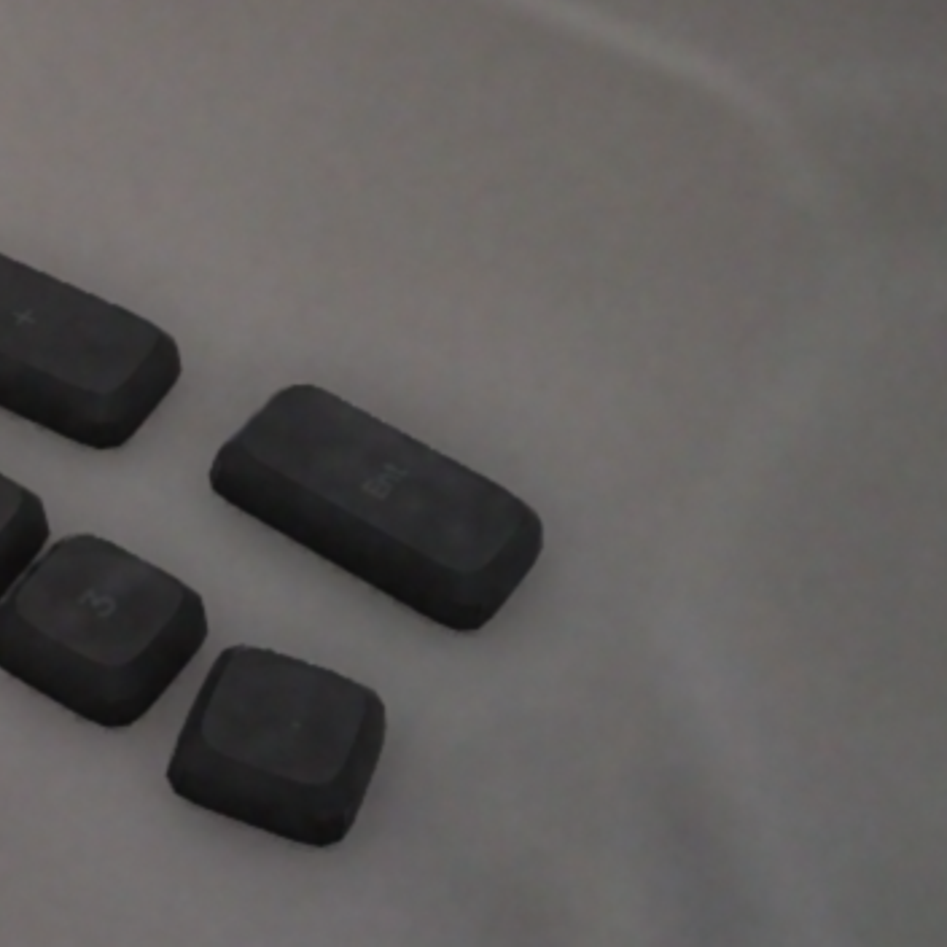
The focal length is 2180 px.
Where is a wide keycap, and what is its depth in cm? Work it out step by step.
Pixel: (480, 555)
Endpoints: (242, 423), (518, 583)
Span in pixels = √((518 - 242)² + (583 - 423)²) = 319 px
Actual span ≈ 3.5 cm
Depth = focal length × actual span / span in pixels = 2180 × 3.5 / 319 = 23.9 cm
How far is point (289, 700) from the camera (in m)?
0.215
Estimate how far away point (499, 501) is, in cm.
23.6
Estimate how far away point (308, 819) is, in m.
0.208
